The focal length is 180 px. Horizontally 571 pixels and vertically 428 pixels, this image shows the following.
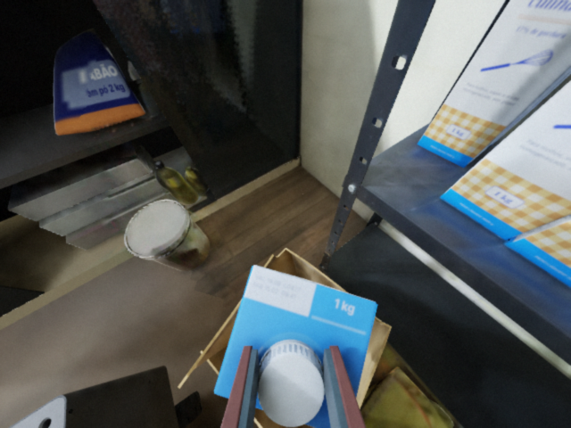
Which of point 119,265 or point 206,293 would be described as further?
point 119,265

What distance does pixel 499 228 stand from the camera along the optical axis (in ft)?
0.645

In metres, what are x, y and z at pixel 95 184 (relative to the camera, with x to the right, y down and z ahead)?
(-0.667, -0.105, 0.615)

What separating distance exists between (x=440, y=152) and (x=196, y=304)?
77.4cm

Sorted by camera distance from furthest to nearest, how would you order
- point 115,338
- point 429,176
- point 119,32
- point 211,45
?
point 115,338, point 211,45, point 119,32, point 429,176

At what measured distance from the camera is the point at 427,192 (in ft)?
0.786

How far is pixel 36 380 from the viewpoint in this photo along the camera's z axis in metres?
0.529

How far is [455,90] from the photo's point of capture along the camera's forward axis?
222 millimetres

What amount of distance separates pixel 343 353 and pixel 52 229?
985 mm

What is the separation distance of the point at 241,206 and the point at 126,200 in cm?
44.0

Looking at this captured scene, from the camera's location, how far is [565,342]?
155 millimetres

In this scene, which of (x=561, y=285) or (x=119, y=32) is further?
(x=119, y=32)

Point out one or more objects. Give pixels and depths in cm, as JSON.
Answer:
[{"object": "white pail", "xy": [173, 238], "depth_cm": 53.2}]

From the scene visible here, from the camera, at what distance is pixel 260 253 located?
0.710 metres

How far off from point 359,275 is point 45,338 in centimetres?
106.7

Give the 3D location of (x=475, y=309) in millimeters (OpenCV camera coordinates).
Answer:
(547, 276, 504)

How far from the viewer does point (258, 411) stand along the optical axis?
11.04 inches

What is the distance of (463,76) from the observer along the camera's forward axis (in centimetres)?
21.0
